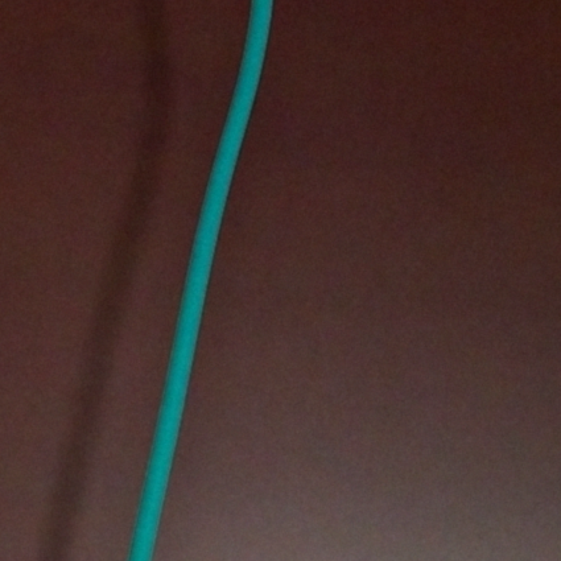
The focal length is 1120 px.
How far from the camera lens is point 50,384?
15.9cm

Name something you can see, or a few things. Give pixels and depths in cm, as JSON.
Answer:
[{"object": "teal wire", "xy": [143, 545], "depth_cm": 11.2}]

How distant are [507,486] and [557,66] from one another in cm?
7.1

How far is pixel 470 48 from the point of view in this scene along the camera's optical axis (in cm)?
19.0

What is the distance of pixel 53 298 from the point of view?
164 millimetres

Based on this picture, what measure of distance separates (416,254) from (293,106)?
3.1cm

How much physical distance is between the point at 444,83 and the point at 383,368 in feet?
0.165

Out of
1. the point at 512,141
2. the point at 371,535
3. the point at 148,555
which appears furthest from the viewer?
the point at 512,141

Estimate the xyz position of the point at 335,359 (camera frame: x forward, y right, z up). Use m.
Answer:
(0.167, 0.008, -0.012)

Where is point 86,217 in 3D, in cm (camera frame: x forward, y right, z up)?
(17.0, -3.0, 1.0)

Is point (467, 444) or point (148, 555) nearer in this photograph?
point (148, 555)

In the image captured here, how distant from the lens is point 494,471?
6.43 inches

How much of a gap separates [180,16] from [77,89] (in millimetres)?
22

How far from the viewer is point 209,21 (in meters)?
0.186

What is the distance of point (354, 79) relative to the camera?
0.185m

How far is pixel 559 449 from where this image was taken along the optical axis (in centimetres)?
16.6

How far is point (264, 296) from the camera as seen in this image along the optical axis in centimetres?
16.9
